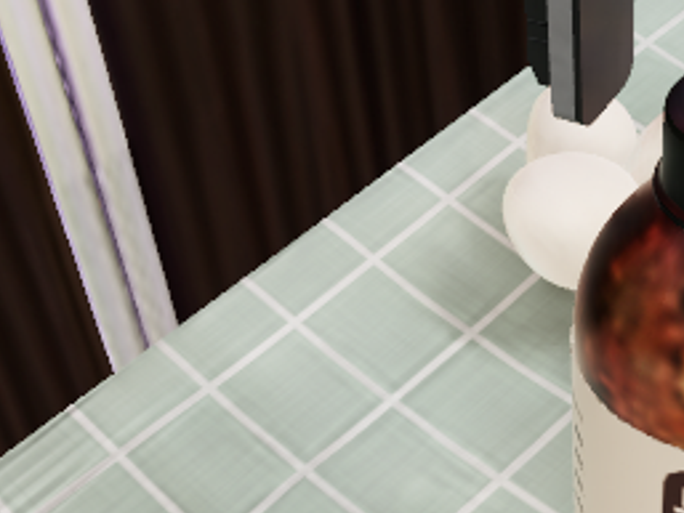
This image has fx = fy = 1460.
The estimated depth of the spot at pixel (x=573, y=142) from the camera is 47.5 centimeters.
The distance from the camera to the spot at pixel (x=57, y=498) is 45.1 centimeters.
A straight line from the spot at pixel (x=573, y=142) to the spot at pixel (x=546, y=471) would be 10.5 centimeters long.
From the spot at pixel (x=491, y=205) to the spot at pixel (x=288, y=471) it is 13.0 centimeters.
By my estimate, the spot at pixel (x=288, y=471) is 46.0 centimeters from the camera.
By my estimate, the spot at pixel (x=592, y=22) is 27.7 centimeters from the camera.
